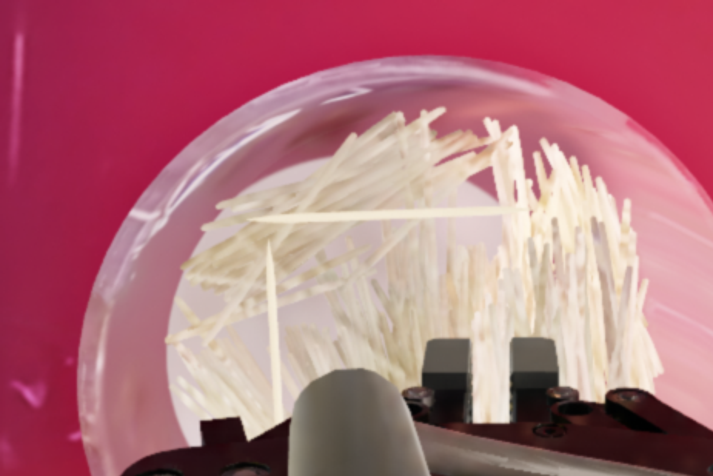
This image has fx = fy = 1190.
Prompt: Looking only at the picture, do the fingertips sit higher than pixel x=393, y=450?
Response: yes

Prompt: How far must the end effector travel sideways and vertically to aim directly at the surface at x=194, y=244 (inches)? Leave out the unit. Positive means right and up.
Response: (-2.6, 0.4)

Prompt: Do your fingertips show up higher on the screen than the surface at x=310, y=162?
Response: no

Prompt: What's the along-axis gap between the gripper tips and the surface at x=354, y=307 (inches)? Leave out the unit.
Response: 2.5

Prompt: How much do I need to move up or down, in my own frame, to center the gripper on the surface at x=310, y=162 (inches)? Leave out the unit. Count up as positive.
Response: 1.1

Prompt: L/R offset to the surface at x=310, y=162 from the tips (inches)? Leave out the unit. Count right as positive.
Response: -1.6

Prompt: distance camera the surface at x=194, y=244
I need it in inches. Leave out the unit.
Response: 10.5

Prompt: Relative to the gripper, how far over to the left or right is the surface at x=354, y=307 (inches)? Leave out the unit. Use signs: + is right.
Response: -1.2

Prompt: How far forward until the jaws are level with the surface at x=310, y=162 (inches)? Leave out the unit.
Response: 2.7

